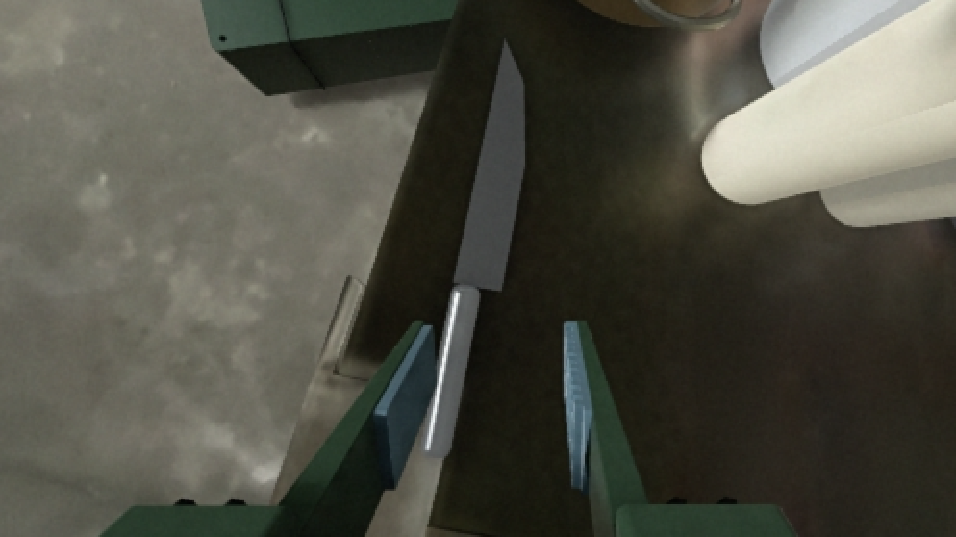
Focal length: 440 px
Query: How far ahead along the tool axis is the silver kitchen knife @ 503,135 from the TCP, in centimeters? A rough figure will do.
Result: 20
